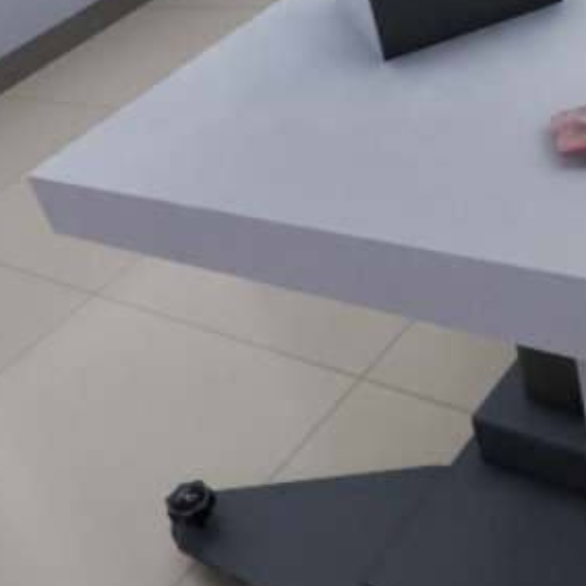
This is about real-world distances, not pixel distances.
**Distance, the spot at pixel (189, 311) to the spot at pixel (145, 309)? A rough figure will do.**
0.1 meters

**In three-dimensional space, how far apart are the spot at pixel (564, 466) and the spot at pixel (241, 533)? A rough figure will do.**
0.4 meters

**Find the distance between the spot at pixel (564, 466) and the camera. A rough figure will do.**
1.2 meters

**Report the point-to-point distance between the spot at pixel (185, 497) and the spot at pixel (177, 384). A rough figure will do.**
0.4 meters

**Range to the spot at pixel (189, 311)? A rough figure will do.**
1.8 meters

